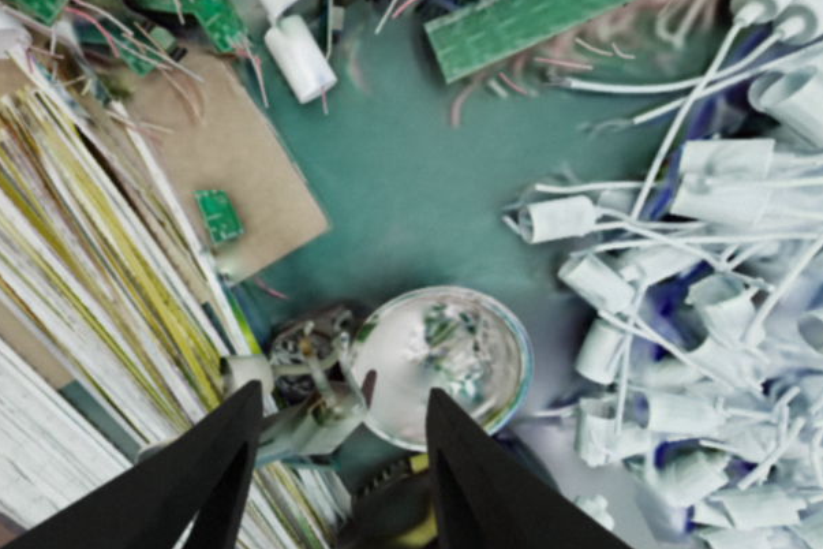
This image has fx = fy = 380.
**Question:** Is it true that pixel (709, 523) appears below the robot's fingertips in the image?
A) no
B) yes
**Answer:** B)

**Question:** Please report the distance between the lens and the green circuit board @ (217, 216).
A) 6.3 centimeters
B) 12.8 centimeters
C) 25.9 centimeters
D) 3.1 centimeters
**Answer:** C)

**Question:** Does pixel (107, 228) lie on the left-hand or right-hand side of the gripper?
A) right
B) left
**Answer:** B)

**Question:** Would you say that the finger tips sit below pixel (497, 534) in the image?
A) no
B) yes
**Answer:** A)

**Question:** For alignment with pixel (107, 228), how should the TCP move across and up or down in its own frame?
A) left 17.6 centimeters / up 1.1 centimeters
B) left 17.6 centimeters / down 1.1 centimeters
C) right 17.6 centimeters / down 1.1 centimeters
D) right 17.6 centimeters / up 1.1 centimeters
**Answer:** B)

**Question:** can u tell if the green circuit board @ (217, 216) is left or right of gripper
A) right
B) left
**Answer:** B)

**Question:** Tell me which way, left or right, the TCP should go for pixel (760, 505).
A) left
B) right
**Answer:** B)

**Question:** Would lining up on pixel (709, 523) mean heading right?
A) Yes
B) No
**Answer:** A)

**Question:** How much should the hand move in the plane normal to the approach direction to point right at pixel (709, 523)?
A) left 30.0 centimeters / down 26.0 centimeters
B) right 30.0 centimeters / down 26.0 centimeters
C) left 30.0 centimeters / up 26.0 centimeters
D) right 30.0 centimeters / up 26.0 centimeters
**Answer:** B)

